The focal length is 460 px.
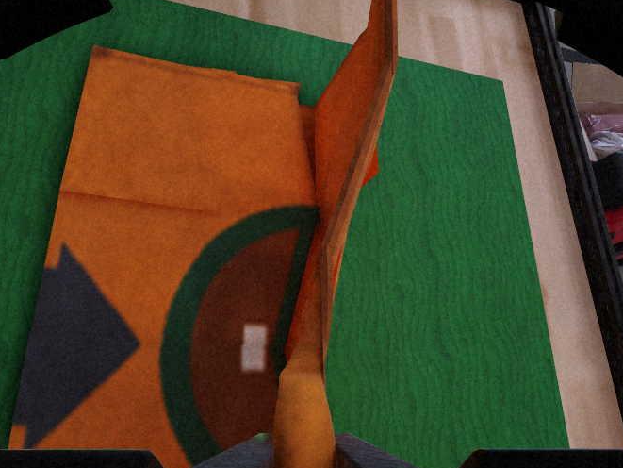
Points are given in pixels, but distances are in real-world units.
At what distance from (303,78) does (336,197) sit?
0.367 feet

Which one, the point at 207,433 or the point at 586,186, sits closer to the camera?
the point at 207,433

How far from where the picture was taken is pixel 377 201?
1.016 feet

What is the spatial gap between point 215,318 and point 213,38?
0.188 m

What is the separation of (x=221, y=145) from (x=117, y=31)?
0.337 ft

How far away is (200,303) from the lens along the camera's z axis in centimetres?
24.0

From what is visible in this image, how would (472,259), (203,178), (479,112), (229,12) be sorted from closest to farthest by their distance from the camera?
(203,178), (472,259), (479,112), (229,12)

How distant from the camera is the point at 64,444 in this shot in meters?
0.201

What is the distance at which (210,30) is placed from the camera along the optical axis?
0.310 metres

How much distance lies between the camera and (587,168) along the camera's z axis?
484 millimetres

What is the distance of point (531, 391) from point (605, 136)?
1.381m

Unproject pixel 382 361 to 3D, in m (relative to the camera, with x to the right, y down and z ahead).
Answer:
(0.041, 0.075, 0.273)

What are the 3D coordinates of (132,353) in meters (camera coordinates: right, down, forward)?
(-0.087, 0.058, 0.222)

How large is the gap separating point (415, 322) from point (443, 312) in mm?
22

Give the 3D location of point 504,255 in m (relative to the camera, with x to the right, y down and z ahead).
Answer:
(0.136, 0.015, 0.331)

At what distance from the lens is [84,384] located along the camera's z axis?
0.691 ft

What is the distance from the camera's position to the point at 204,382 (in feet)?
0.749

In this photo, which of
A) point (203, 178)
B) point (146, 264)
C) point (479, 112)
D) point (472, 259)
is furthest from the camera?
point (479, 112)

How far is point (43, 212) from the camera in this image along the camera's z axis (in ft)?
0.778

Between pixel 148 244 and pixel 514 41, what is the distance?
1.636ft

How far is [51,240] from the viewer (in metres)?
0.228

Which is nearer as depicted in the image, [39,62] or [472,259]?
[39,62]

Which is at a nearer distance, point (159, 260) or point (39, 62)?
point (159, 260)
